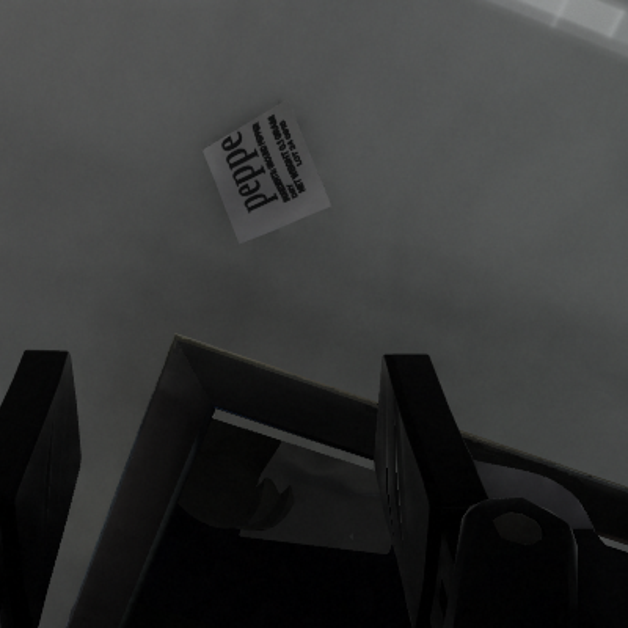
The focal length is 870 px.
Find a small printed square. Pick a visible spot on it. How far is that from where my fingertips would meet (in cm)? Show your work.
Where the fingertips would meet: at (229, 394), depth ≈ 13.9 cm
Small printed square: at (269, 173), depth ≈ 21.7 cm
Ahead = object depth - fingertip depth = 21.7 - 13.9 = 7.8 cm
Right of the fingertips ≈ 0.8 cm
Down from the fingertips ≈ -4.8 cm
Total distance = √(ahead² + right² + down²) = √(7.8² + 0.8² + (-4.8)²) = 9.2 cm
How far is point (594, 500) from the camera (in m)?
0.258
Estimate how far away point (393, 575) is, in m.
0.604
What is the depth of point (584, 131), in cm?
21.4
